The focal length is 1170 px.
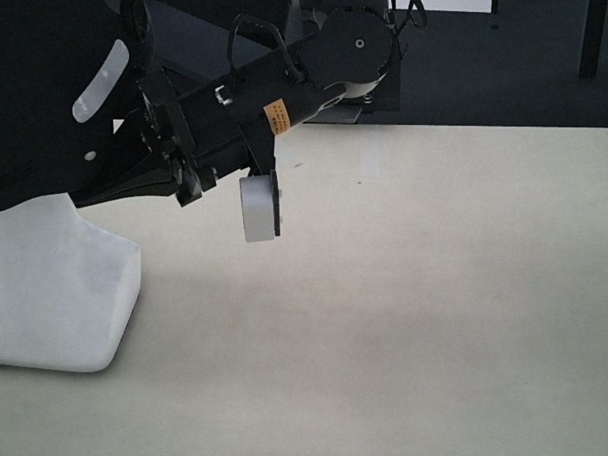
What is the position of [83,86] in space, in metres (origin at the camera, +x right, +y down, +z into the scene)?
(-0.148, -0.095, 0.790)

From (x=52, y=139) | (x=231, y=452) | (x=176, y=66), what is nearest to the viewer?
(x=52, y=139)

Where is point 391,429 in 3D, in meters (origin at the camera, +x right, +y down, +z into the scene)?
(0.068, 0.157, 0.914)

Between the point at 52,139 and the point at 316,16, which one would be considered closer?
the point at 52,139

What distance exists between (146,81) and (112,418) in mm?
295

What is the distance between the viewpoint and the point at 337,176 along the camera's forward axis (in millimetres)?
1171

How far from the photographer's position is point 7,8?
2.442 feet

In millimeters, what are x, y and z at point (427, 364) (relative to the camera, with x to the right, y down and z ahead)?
(102, 112, 967)

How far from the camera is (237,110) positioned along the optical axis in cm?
83.3

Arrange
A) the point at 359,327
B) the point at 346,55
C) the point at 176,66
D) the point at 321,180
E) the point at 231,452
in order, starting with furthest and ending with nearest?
the point at 176,66, the point at 321,180, the point at 359,327, the point at 231,452, the point at 346,55

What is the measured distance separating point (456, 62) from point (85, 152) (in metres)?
2.05

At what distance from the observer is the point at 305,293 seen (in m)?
1.04

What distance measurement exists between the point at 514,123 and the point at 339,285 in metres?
1.60

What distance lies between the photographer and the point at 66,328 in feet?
3.10

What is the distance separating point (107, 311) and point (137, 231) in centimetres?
17.0

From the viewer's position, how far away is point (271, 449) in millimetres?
902

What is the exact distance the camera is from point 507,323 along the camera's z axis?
1002mm

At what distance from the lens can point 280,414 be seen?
0.93 meters

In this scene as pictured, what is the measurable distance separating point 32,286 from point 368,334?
11.07 inches

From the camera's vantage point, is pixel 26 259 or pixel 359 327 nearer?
pixel 26 259

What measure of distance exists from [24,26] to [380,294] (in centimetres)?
42.0

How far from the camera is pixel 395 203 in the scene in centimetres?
113.6

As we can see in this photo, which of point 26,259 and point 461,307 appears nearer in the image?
point 26,259
